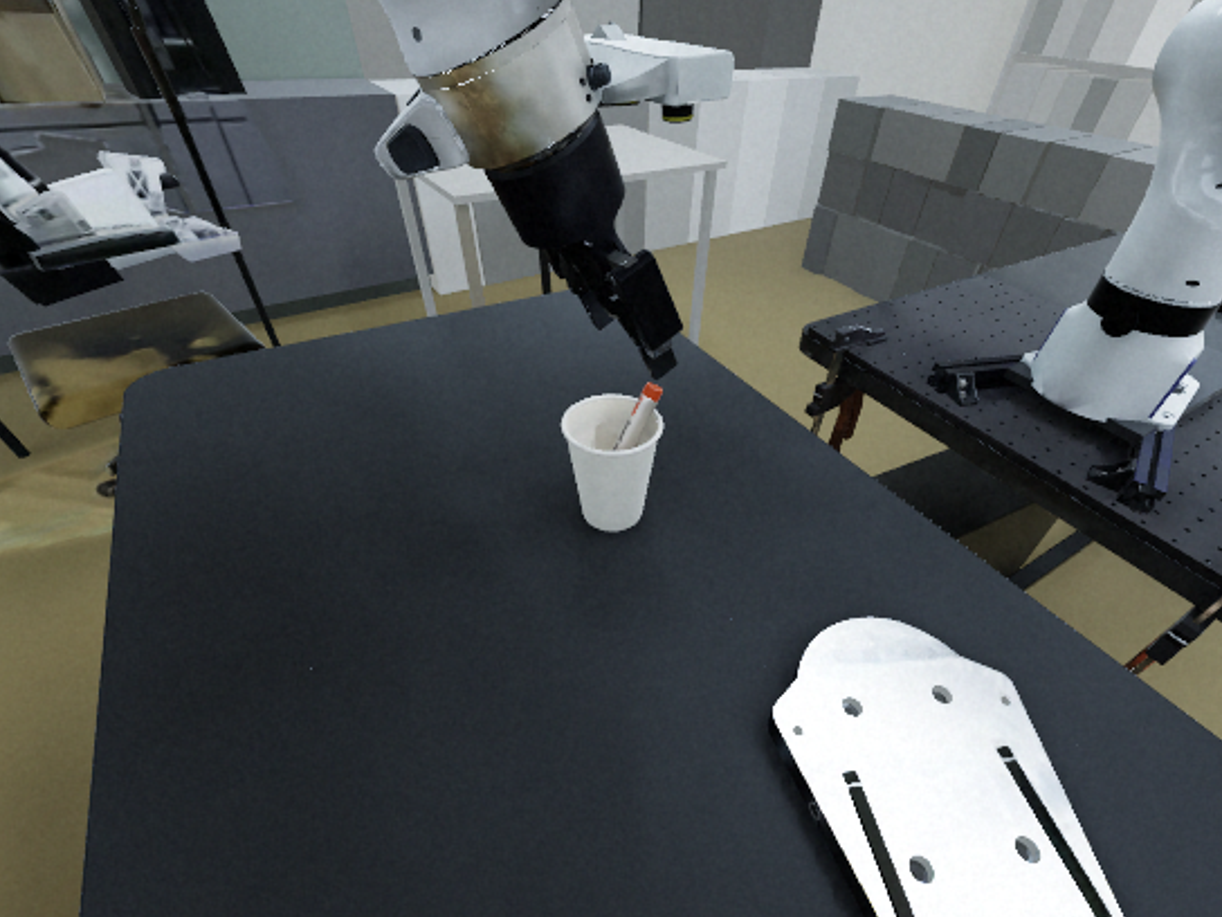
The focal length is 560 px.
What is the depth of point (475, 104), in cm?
27.0
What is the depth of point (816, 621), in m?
0.477
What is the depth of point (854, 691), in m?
0.410
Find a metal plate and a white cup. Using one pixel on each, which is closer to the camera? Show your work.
Metal plate: at (1045, 909), depth ≈ 31.7 cm
White cup: at (623, 482), depth ≈ 48.9 cm
Comparison: 31.7 < 48.9
Answer: metal plate
